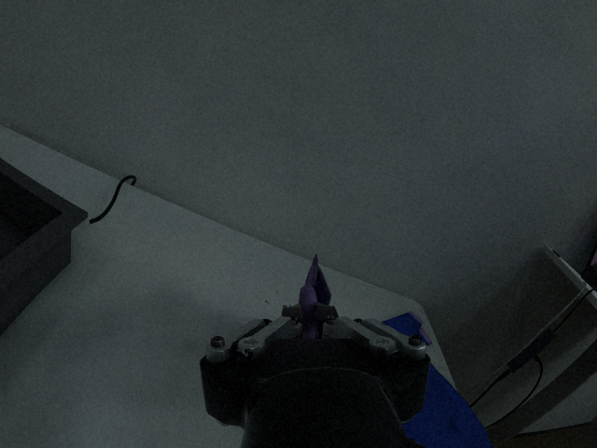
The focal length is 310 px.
[request] Compute the depth of the point at x=339, y=105 in camera coordinates.
[reply] 0.464m.
[request] Compute the depth of the point at x=159, y=303 in camera coordinates.
[reply] 0.347m.
[request] Compute the depth of the point at x=183, y=221 in camera coordinates.
[reply] 0.506m.
[request] Compute the depth of the point at x=552, y=358 in camera coordinates.
[reply] 0.861m.
